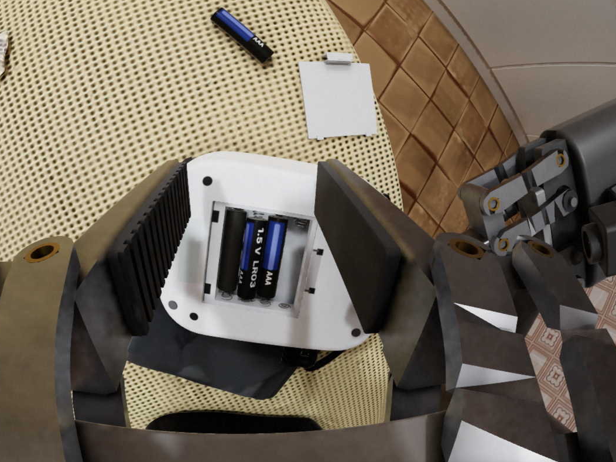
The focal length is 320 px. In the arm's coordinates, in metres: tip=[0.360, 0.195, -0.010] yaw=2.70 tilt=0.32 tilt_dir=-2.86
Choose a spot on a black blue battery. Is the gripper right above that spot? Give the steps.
Black blue battery: at (245, 39)
Where the gripper would land: (231, 177)
Error right in the image ≈ 0.014 m
Error up in the image ≈ 0.082 m
Image right, in the arm's axes = (cos(yaw), sin(yaw)) = (cos(2.70), sin(2.70)) = (-0.904, 0.427)
Image up, in the arm's axes = (-sin(yaw), cos(yaw)) = (-0.427, -0.904)
Move = error right × image right + error up × image up = 0.014 × (-0.904, 0.427) + 0.082 × (-0.427, -0.904) = (-0.048, -0.068) m
Target = tip + move = (0.360, 0.195) + (-0.048, -0.068) = (0.312, 0.127) m
Length of the move = √((-0.048)² + (-0.068)²) = 0.083 m
Lined up (within 0.02 m)? 0.083 ≥ 0.02, so no
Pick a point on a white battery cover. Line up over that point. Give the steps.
White battery cover: at (349, 104)
Where the gripper would land: (231, 177)
Error right in the image ≈ 0.086 m
Error up in the image ≈ 0.047 m
Image right, in the arm's axes = (cos(yaw), sin(yaw)) = (cos(2.70), sin(2.70)) = (-0.904, 0.427)
Image up, in the arm's axes = (-sin(yaw), cos(yaw)) = (-0.427, -0.904)
Move = error right × image right + error up × image up = 0.086 × (-0.904, 0.427) + 0.047 × (-0.427, -0.904) = (-0.098, -0.006) m
Target = tip + move = (0.360, 0.195) + (-0.098, -0.006) = (0.262, 0.189) m
Length of the move = √((-0.098)² + (-0.006)²) = 0.098 m
Lined up to begin with (within 0.02 m)? 0.098 ≥ 0.02, so no
